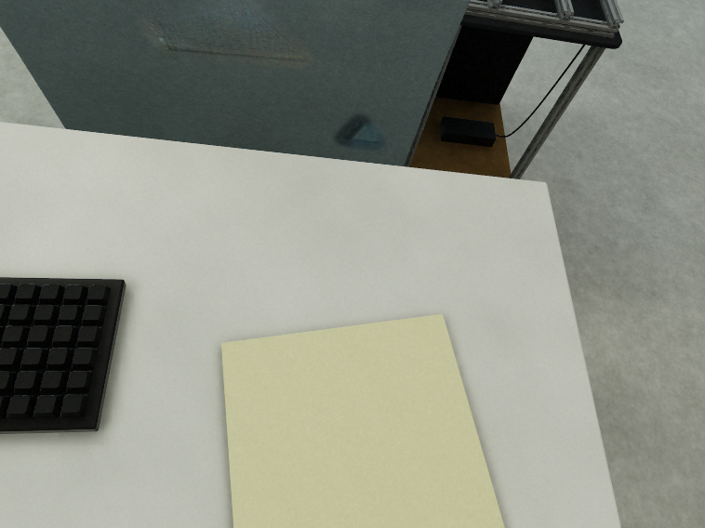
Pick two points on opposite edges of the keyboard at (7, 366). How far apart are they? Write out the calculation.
Real size ≈ 13.4 cm
Edges: (7, 277), (7, 433)
Apparent size = 433 - 277 = 156 px
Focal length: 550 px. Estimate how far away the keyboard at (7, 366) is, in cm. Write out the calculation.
Depth = focal length · real size / apparent size = 550 · 13.4 / 156 = 47.2 cm
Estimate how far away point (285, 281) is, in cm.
53.7
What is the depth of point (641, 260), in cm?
154.1
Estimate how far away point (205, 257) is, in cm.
53.7
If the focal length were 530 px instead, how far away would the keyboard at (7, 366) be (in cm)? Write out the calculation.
Depth = focal length · real size / apparent size = 530 · 13.4 / 156 = 45.5 cm
